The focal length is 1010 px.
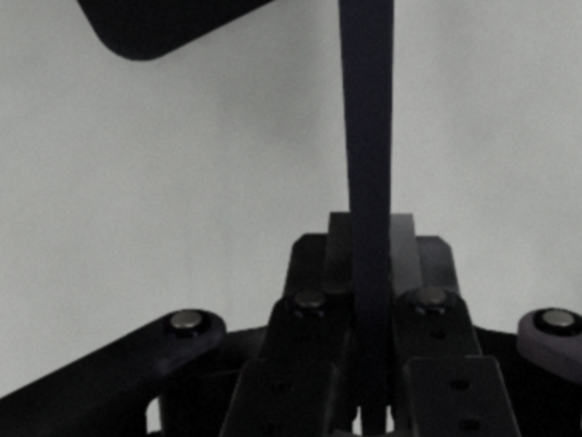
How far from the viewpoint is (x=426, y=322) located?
150 millimetres

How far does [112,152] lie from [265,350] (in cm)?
29.5

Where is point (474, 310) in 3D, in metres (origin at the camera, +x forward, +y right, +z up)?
(0.440, 0.080, -0.040)

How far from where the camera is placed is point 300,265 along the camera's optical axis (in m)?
0.181

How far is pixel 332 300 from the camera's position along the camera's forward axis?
0.509 feet

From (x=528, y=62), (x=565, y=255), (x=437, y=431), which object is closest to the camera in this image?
(x=437, y=431)

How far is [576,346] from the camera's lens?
142 millimetres

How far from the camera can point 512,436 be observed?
115mm

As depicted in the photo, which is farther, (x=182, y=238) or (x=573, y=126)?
(x=182, y=238)

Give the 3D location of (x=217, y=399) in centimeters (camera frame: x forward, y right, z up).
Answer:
(15.0, -1.1, -2.7)

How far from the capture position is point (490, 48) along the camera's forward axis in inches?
15.74

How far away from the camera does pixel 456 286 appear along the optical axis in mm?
174

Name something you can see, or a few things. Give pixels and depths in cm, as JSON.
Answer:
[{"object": "book", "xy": [361, 13], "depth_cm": 14.3}]

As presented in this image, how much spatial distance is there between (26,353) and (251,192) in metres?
0.128

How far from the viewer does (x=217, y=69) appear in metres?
0.411

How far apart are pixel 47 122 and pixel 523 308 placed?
0.712 ft

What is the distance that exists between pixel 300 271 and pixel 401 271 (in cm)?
1.9

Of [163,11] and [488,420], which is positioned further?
[163,11]
